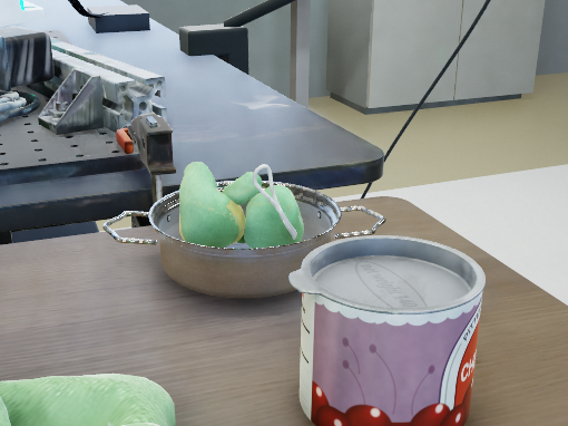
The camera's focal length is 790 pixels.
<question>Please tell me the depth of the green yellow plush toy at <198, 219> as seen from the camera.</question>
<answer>I'd say 39.7 centimeters.</answer>
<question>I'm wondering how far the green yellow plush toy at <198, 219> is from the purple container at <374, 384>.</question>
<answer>Estimated: 15.8 centimeters.</answer>
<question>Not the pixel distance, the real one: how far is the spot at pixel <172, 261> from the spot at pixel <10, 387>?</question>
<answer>I'd say 13.2 centimeters.</answer>
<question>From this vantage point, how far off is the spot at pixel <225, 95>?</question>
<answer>Maybe 76.9 centimeters.</answer>
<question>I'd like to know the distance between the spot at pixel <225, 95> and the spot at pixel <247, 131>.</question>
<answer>Estimated: 13.0 centimeters.</answer>
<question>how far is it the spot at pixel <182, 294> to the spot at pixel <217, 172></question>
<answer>That's roughly 17.7 centimeters.</answer>
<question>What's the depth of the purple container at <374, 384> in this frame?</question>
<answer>Depth: 26.7 centimeters.</answer>
